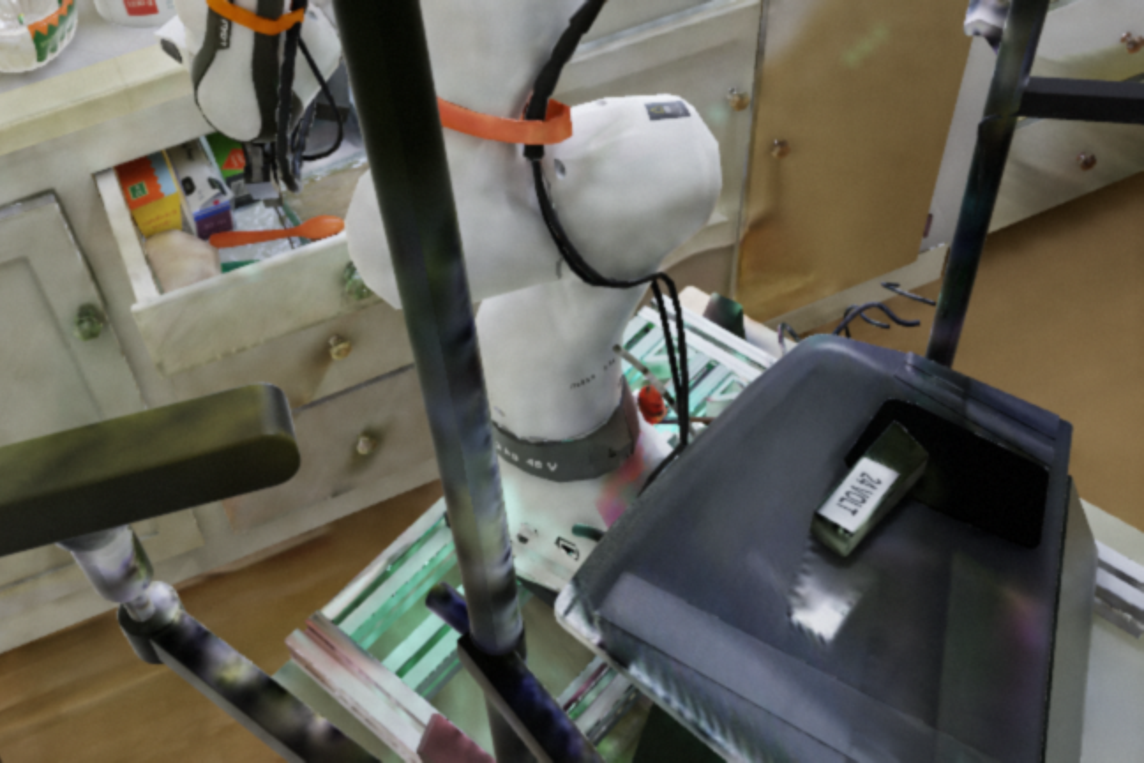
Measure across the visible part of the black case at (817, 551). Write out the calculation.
Physical size ≈ 29.4 cm
Opposite edges: (607, 531), (1057, 575)
Apparent size = √((1057 - 607)² + (575 - 531)²) = 452 px
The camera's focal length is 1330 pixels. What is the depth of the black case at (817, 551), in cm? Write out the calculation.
Distance = focal length · physical size / apparent size = 1330 · 29.4 / 452 = 86.5 cm
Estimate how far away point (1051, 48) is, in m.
1.968
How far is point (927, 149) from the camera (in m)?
2.027
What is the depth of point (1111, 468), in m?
2.052
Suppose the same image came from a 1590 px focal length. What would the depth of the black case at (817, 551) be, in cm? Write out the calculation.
Distance = focal length · physical size / apparent size = 1590 · 29.4 / 452 = 103.4 cm
